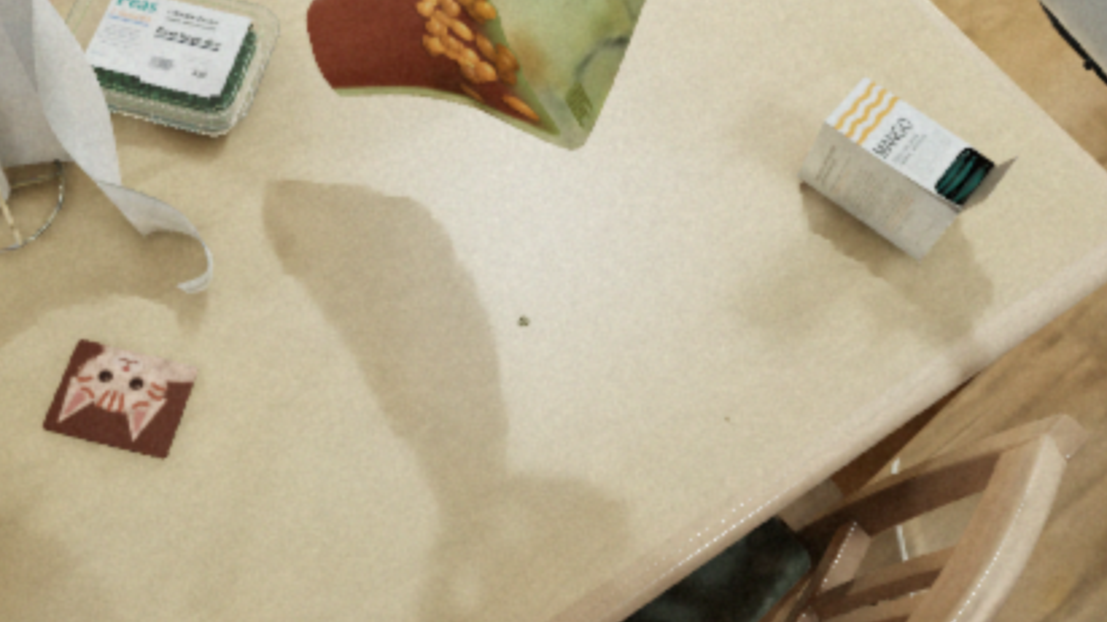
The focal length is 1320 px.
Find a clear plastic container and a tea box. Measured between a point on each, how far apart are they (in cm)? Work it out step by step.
Clear plastic container: at (149, 39), depth: about 117.1 cm
Tea box: at (874, 181), depth: about 113.1 cm
Offset in the image plane: about 64.3 cm
Depth offset = 117.1 - 113.1 = 4.0 cm
Total distance = sqrt(offset in the image plane^2 + depth offset^2) = sqrt(64.3^2 + 4.0^2) = 64.4 cm
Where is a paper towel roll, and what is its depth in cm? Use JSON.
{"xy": [9, 30], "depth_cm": 100.4}
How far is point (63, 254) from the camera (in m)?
1.107
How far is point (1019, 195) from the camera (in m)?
1.207
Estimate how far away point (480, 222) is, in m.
1.152
